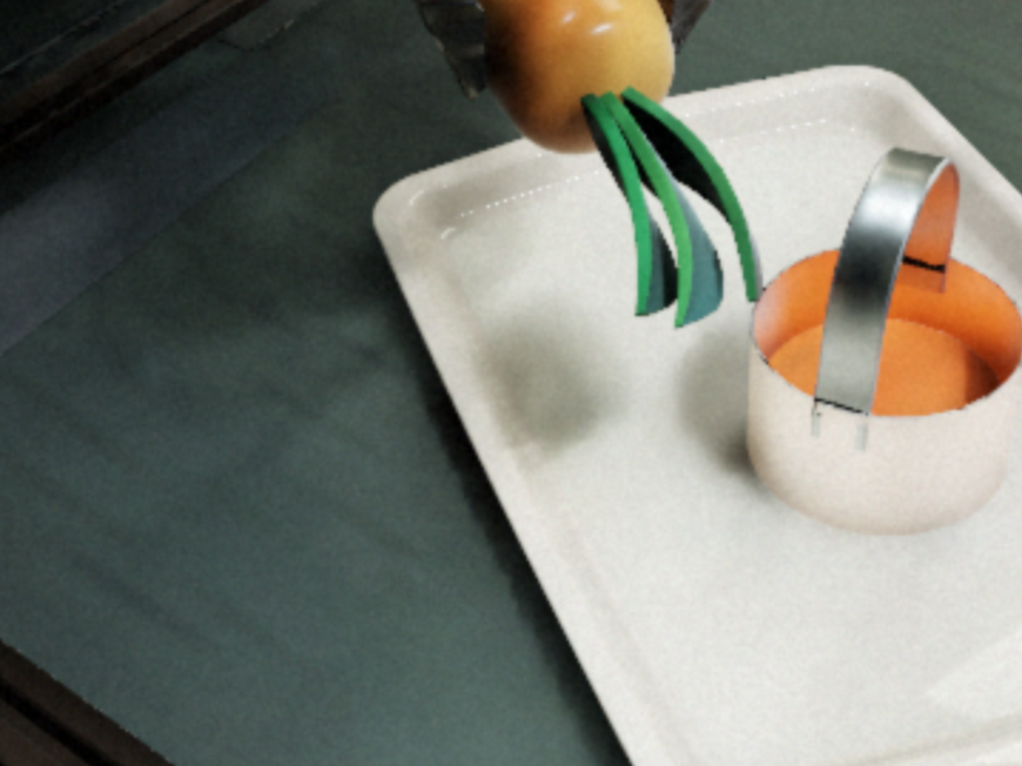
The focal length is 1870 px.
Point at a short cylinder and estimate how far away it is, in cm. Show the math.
Position in the image: (935, 476)
Opposite edges: (888, 150), (888, 535)
Size in the image = 535 − 150 = 385 px
Actual size ≈ 8.1 cm
Distance from the camera = focal length × actual size / size in the image = 1870 × 8.1 / 385 = 39.3 cm
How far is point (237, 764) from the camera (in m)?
0.36
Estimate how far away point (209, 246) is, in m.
0.49
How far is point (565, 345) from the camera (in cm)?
44.4
